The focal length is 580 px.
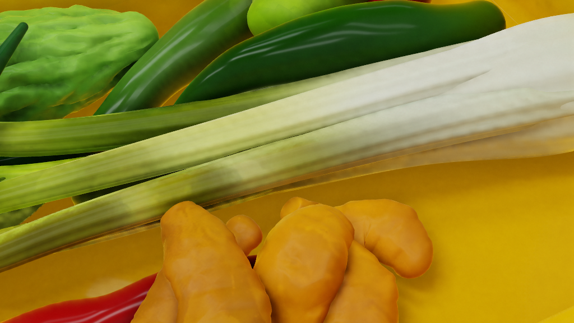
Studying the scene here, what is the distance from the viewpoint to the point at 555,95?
19.7 centimetres

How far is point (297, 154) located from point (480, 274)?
3.02 inches

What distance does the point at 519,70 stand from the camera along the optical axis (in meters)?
0.200

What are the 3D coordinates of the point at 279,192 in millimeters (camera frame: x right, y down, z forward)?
(-3, 12, 224)

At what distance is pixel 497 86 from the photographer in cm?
20.0

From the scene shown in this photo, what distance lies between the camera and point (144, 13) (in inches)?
11.48

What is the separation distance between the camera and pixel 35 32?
0.245 m

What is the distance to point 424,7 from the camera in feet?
0.773

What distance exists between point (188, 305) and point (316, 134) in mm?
74

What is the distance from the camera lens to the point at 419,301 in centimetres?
19.9

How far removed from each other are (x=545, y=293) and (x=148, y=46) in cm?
19.3

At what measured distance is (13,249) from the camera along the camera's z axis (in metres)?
0.195

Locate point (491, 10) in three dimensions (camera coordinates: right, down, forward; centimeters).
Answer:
(8.8, -6.5, 25.0)

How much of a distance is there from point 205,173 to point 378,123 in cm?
6.2

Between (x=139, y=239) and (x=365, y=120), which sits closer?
(x=365, y=120)

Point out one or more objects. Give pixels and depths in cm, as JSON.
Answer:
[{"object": "spring onion", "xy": [11, 40], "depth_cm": 22.7}, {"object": "long leafy vegetable", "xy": [444, 95], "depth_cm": 20.3}]

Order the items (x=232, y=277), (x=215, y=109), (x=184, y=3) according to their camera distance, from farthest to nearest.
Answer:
(x=184, y=3) → (x=215, y=109) → (x=232, y=277)

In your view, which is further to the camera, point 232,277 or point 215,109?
point 215,109
